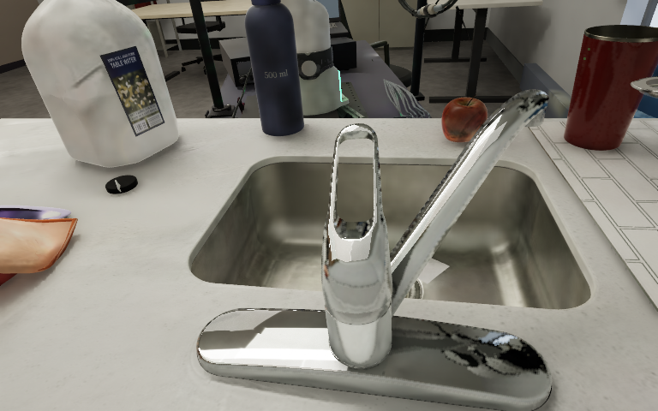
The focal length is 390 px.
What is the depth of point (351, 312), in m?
0.23
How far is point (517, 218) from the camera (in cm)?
56.9
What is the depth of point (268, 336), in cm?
29.4
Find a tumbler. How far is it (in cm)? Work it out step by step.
Pixel: (597, 98)
Endpoints: (600, 150), (625, 24)
Apparent size = sqrt((625 - 600)**2 + (150 - 24)**2) = 128 px
Actual size ~ 16.1 cm
Distance from the camera = focal length * actual size / apparent size = 390 * 16.1 / 128 = 49.1 cm
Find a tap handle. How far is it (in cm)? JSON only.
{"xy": [367, 254], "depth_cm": 23.4}
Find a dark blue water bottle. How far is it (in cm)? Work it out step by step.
Pixel: (281, 78)
Endpoints: (267, 5), (281, 136)
Apparent size = sqrt((281 - 267)**2 + (136 - 5)**2) = 132 px
Actual size ~ 19.0 cm
Distance from the camera = focal length * actual size / apparent size = 390 * 19.0 / 132 = 56.1 cm
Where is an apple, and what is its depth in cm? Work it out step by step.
Pixel: (457, 113)
Endpoints: (446, 137), (477, 99)
Apparent size = sqrt((477 - 446)**2 + (137 - 99)**2) = 49 px
Actual size ~ 6.9 cm
Distance from the camera = focal length * actual size / apparent size = 390 * 6.9 / 49 = 54.9 cm
